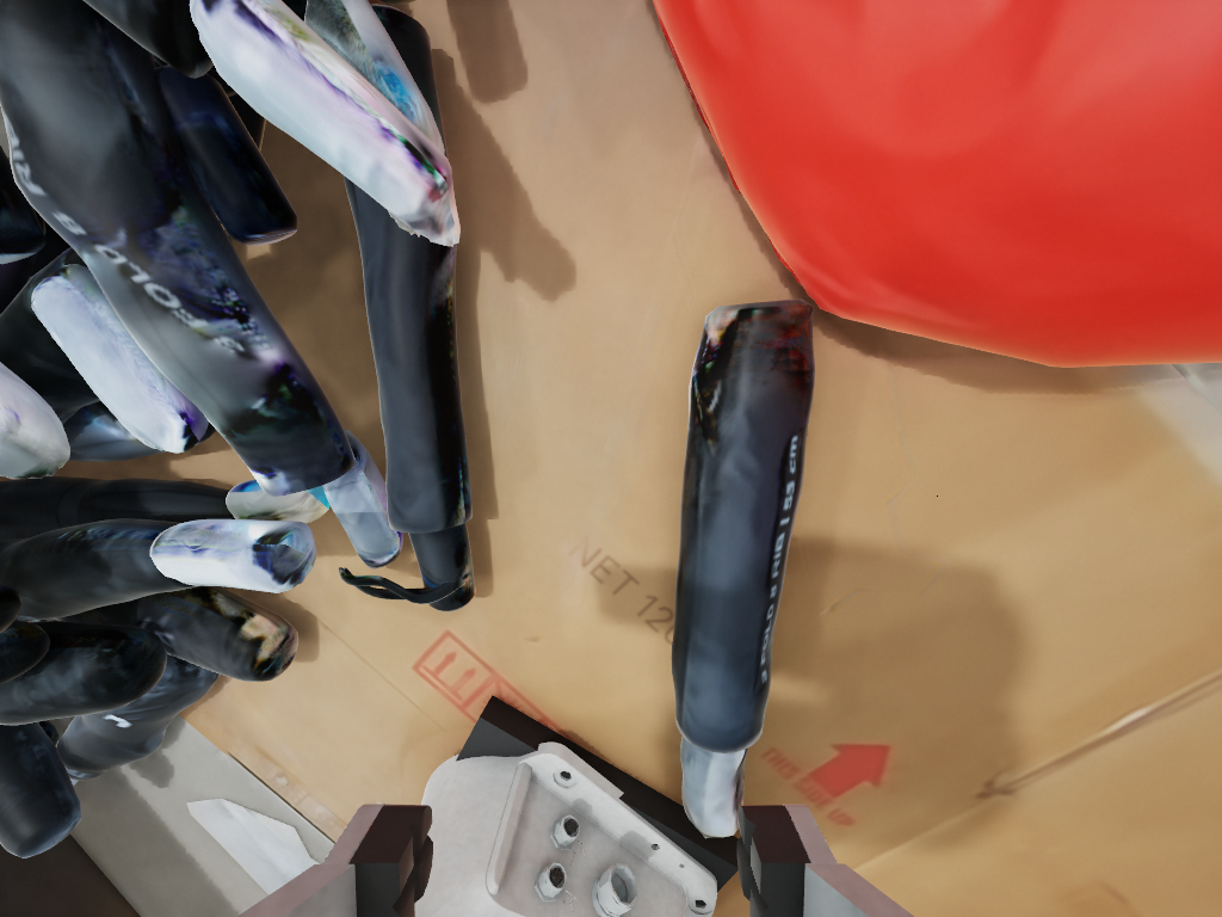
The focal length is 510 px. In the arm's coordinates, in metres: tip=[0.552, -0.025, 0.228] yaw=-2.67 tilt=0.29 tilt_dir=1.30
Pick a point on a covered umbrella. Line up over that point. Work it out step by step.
Covered umbrella: pixel (724, 560)
Going straight down, the gripper lands at: (667, 504)
Offset right in the picture ≈ 0.034 m
Offset up in the picture ≈ -0.011 m
Picture right, in the arm's axes = (cos(yaw), sin(yaw)) = (cos(-2.67), sin(-2.67)) = (-0.891, -0.454)
Picture up, in the arm's axes = (-sin(yaw), cos(yaw)) = (0.454, -0.891)
Move = offset right · picture right + offset up · picture up = 0.034 · (-0.891, -0.454) + (-0.011) · (0.454, -0.891) = (-0.035, -0.006) m
Goal = tip + move = (0.552, -0.025) + (-0.035, -0.006) = (0.517, -0.031) m
Distance to move = √((-0.035)² + (-0.006)²) = 0.036 m
Already lined up (within 0.02 m)? 0.036 ≥ 0.02, so no
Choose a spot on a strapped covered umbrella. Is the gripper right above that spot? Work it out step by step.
Strapped covered umbrella: pixel (399, 338)
Going straight down, the gripper lands at: (667, 504)
Offset right in the picture ≈ -0.135 m
Offset up in the picture ≈ 0.098 m
Picture right, in the arm's axes = (cos(yaw), sin(yaw)) = (cos(-2.67), sin(-2.67)) = (-0.891, -0.454)
Picture up, in the arm's axes = (-sin(yaw), cos(yaw)) = (0.454, -0.891)
Move = offset right · picture right + offset up · picture up = -0.135 · (-0.891, -0.454) + 0.098 · (0.454, -0.891) = (0.165, -0.026) m
Goal = tip + move = (0.552, -0.025) + (0.165, -0.026) = (0.717, -0.051) m
Distance to move = √(0.165² + (-0.026)²) = 0.167 m
Lined up (within 0.02 m)? 0.167 ≥ 0.02, so no
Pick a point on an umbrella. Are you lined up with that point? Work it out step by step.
Umbrella: pixel (146, 562)
Going straight down, the gripper lands at: (667, 504)
Offset right in the picture ≈ -0.275 m
Offset up in the picture ≈ -0.020 m
Picture right, in the arm's axes = (cos(yaw), sin(yaw)) = (cos(-2.67), sin(-2.67)) = (-0.891, -0.454)
Picture up, in the arm's axes = (-sin(yaw), cos(yaw)) = (0.454, -0.891)
Move = offset right · picture right + offset up · picture up = -0.275 · (-0.891, -0.454) + (-0.020) · (0.454, -0.891) = (0.236, 0.143) m
Goal = tip + move = (0.552, -0.025) + (0.236, 0.143) = (0.788, 0.118) m
Distance to move = √(0.236² + 0.143²) = 0.276 m
Lined up (within 0.02 m)? 0.276 ≥ 0.02, so no
